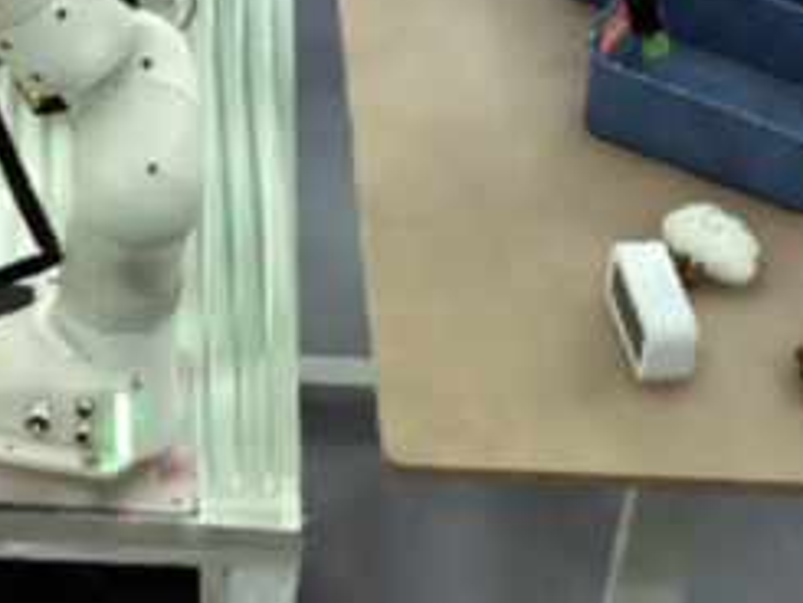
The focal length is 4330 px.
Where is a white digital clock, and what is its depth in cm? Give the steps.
Position in the image: (640, 283)
Endpoints: (626, 242), (677, 379)
Size in pixels = √((677 - 626)² + (379 - 242)²) = 146 px
Physical size ≈ 14.0 cm
Depth = focal length × physical size / size in pixels = 4330 × 14.0 / 146 = 415.2 cm
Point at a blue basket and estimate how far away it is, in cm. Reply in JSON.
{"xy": [758, 93], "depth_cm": 432.2}
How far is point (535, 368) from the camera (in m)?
3.96
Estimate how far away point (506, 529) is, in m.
5.08
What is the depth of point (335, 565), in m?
5.00
